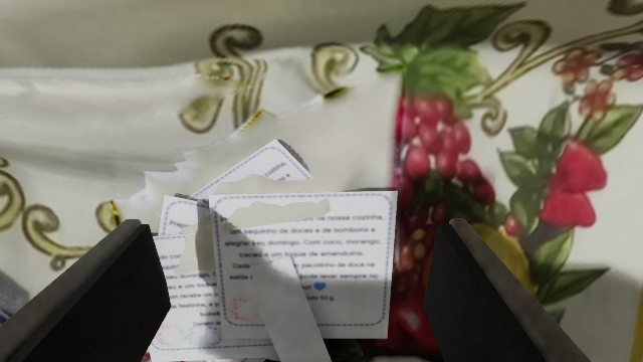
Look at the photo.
To line up with the printed card seen at (x=347, y=241), the gripper must shift right.
Between pixel (x=315, y=107) and pixel (x=615, y=70), the end effector is closest to pixel (x=315, y=107).
From the fingertips, the distance to the thin white paper strip seen at (x=306, y=340) comes to 4.4 cm.
Centering the claw on pixel (x=378, y=104) means moving it 2.5 cm to the right and 3.7 cm up.
Looking down the gripper's axis, the fingertips are behind the printed card seen at (x=347, y=241) by 1.8 cm.
